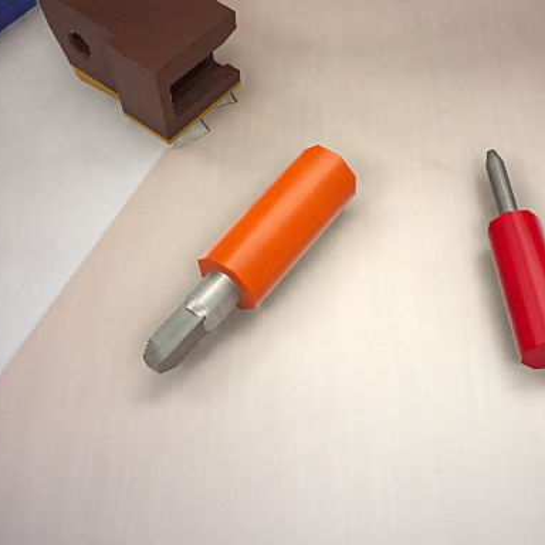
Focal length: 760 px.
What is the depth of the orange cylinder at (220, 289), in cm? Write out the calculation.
Physical size ≈ 7.1 cm
Endpoints: (147, 365), (344, 161)
Size in pixels = √((344 - 147)² + (365 - 161)²) = 284 px
Distance from the camera = focal length · physical size / size in pixels = 760 · 7.1 / 284 = 19.0 cm
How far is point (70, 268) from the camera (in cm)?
19.8
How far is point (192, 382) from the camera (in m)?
0.180
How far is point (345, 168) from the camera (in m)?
0.197
